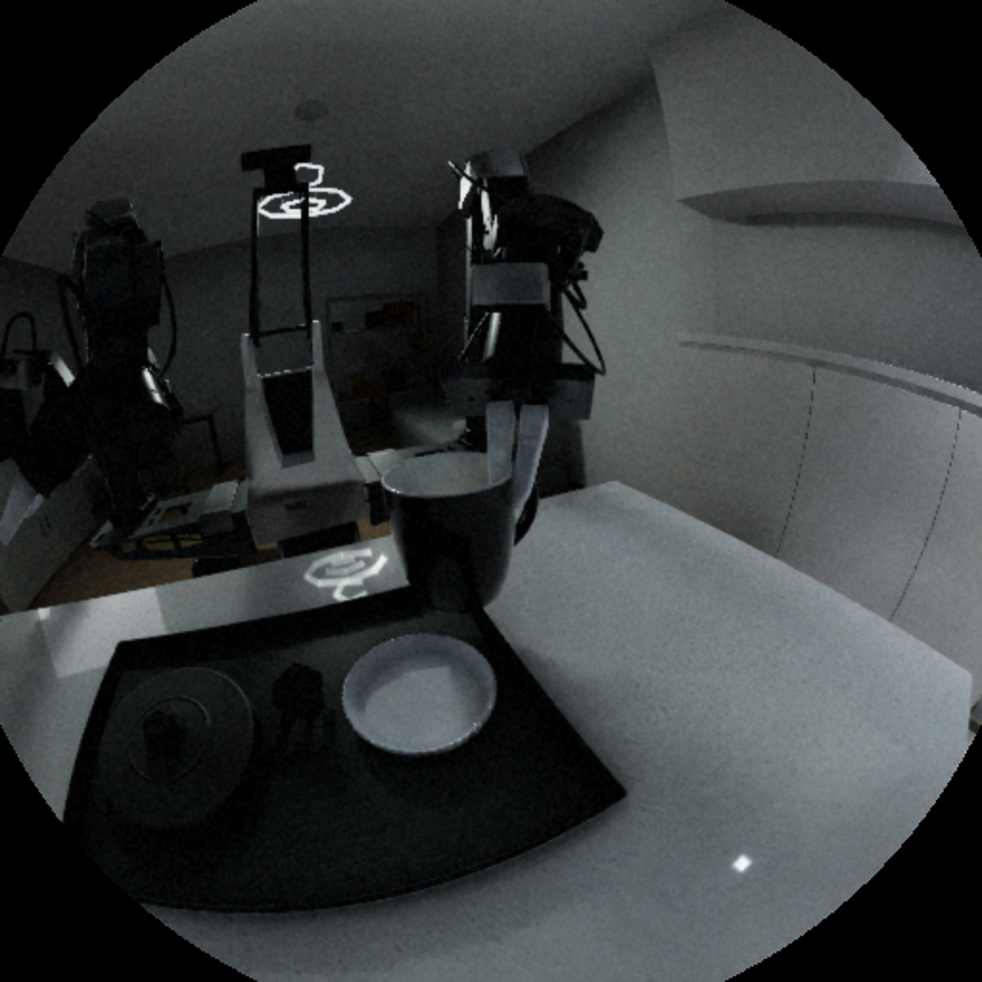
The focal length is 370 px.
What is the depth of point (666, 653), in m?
0.25
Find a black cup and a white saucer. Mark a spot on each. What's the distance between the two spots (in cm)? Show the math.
Black cup: at (467, 549), depth ~ 22.4 cm
White saucer: at (451, 685), depth ~ 23.1 cm
Offset across the image ~ 9.8 cm
Depth offset = 23.1 - 22.4 = 0.7 cm
Total distance = sqrt(offset across the image**2 + depth offset**2) = sqrt(9.8**2 + 0.7**2) = 9.8 cm
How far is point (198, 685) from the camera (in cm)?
18.7
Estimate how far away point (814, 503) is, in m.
0.97
